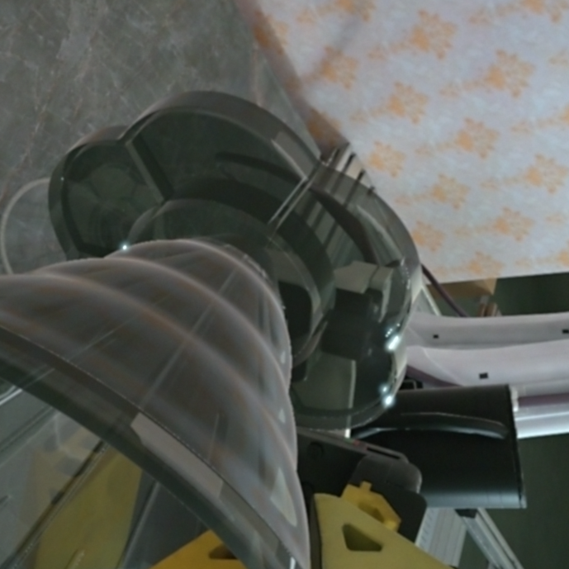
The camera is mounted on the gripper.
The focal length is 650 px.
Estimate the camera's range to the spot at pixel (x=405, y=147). Approximately 0.844 m.
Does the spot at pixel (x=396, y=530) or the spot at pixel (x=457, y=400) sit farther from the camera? The spot at pixel (x=457, y=400).
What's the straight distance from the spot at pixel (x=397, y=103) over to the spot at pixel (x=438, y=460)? Approximately 0.592 m.
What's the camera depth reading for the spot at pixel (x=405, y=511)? Approximately 0.203 m.
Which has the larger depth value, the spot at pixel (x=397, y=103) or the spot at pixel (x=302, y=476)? The spot at pixel (x=397, y=103).
